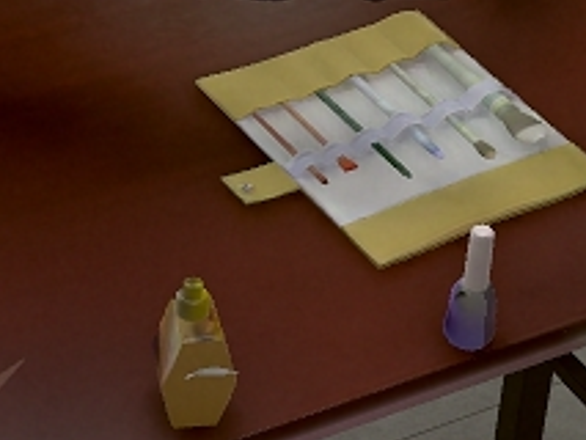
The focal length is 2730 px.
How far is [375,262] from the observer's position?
174.9 cm

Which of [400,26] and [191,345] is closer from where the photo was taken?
[191,345]

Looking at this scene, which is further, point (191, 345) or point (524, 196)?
point (524, 196)

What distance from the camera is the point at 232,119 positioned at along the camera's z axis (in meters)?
1.856

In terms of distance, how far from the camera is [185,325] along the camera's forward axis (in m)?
1.596

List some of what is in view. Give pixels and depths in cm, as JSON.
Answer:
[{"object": "purple nail polish bottle", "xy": [463, 317], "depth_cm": 167.9}, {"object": "gold perfume bottle", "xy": [177, 339], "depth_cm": 159.3}]

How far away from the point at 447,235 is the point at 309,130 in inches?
5.39

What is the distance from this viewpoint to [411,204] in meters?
1.796

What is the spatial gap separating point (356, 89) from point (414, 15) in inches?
3.77

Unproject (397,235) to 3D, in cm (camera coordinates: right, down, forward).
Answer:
(6.8, 1.0, 177.2)

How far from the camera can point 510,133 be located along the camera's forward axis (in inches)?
73.14

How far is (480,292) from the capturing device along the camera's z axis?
167.3cm

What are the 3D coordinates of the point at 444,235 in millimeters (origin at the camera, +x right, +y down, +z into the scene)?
(98, 10, 1775)

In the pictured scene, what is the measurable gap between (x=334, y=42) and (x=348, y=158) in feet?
0.420

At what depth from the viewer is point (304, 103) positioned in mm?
1881

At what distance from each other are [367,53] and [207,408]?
15.57 inches

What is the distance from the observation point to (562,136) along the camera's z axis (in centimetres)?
186.9
